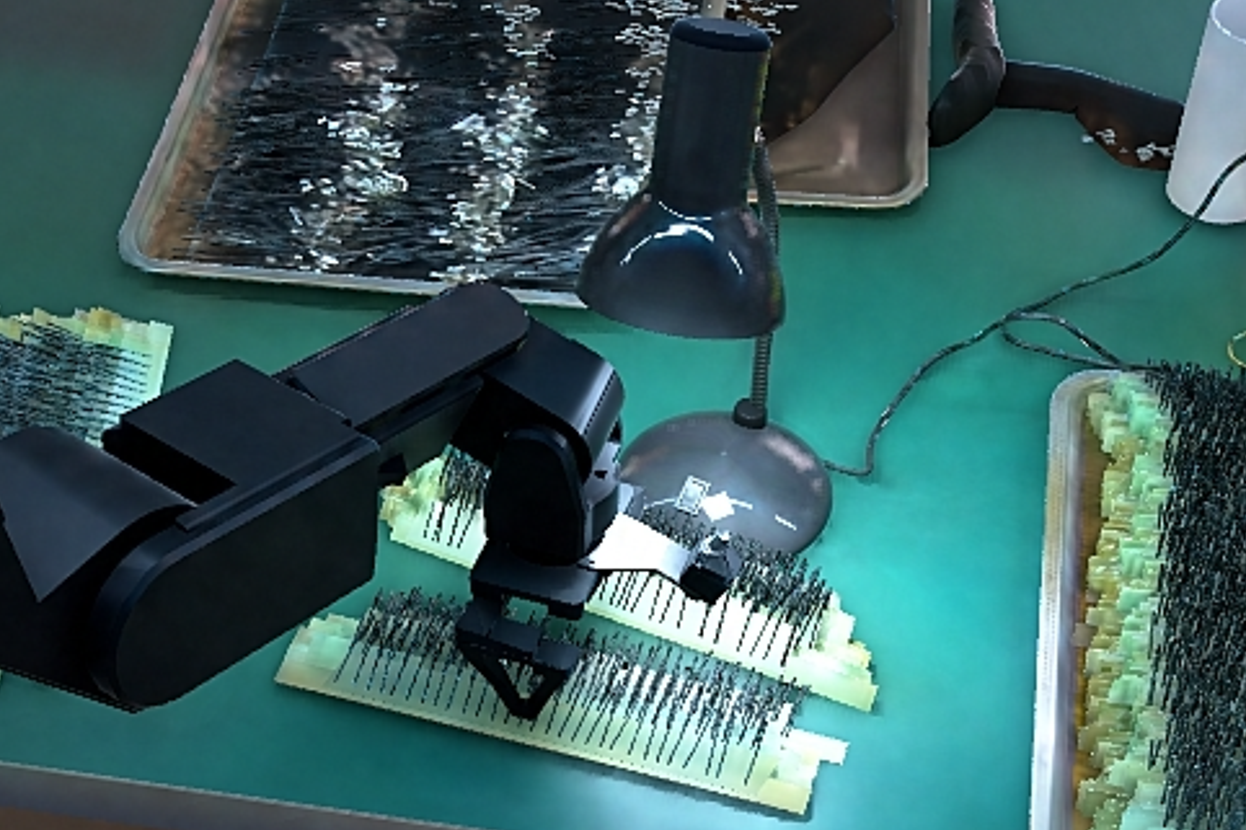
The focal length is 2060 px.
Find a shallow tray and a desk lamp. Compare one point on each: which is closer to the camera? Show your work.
Shallow tray: pixel (1061, 577), depth: about 126.4 cm
Desk lamp: pixel (707, 159), depth: about 105.2 cm
Depths: 105.2 < 126.4
Answer: desk lamp
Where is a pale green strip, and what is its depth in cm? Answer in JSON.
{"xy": [740, 779], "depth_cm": 117.9}
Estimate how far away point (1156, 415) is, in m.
1.34
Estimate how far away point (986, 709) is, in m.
1.23
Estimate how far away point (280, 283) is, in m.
1.42
